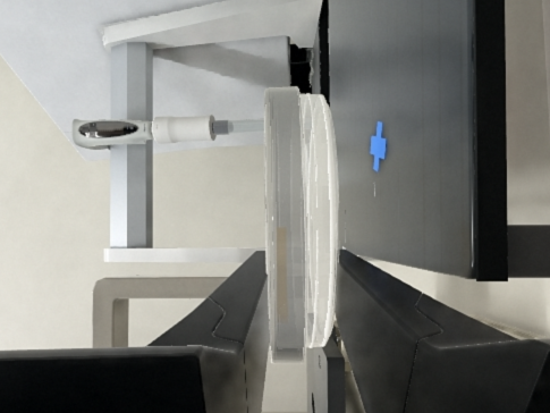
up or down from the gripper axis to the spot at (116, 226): down
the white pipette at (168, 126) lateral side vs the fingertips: left
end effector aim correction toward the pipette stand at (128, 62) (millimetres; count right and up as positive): -171, 54
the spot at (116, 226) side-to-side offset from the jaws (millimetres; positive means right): -188
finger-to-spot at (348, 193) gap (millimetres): 153
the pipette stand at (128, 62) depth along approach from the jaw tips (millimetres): 402
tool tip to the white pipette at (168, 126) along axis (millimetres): 304
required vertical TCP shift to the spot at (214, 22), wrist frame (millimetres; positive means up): 95
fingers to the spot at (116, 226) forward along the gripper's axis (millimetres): 321
